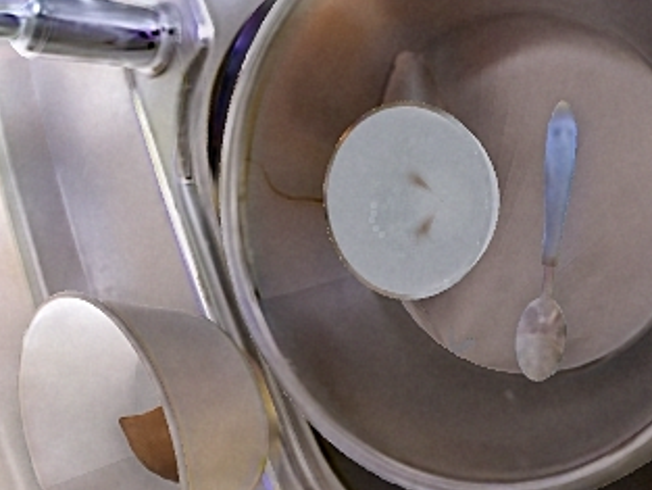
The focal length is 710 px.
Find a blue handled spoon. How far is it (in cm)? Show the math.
Pixel: (538, 363)
Opposite edges: (539, 381), (552, 112)
Apparent span = sqrt((552 - 539)**2 + (381 - 112)**2) = 269 px
Actual span ~ 15.3 cm
Distance from the camera = focal length * actual span / apparent span = 710 * 15.3 / 269 = 40.4 cm
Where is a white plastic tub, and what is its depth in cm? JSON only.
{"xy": [188, 357], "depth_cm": 37.0}
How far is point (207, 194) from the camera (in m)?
0.447
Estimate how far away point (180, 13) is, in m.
0.448
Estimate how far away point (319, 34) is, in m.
0.410
